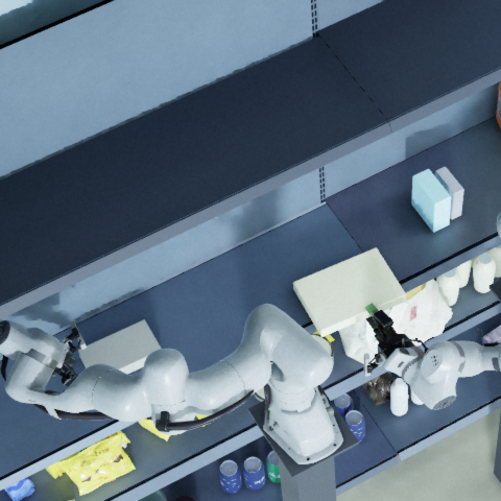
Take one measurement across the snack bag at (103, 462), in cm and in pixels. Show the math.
Actual size: about 16.6 cm
Edges: (71, 478), (124, 452)
Size in the image = sqrt((124 - 71)^2 + (478 - 452)^2) = 59 px
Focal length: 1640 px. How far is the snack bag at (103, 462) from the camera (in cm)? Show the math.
Distance from the camera = focal length * actual size / size in the image = 1640 * 16.6 / 59 = 461.4 cm
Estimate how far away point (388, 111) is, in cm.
400.9
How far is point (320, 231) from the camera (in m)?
4.677
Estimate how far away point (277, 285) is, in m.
4.575
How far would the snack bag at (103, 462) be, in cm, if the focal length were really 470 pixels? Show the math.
Distance from the camera = focal length * actual size / size in the image = 470 * 16.6 / 59 = 132.2 cm
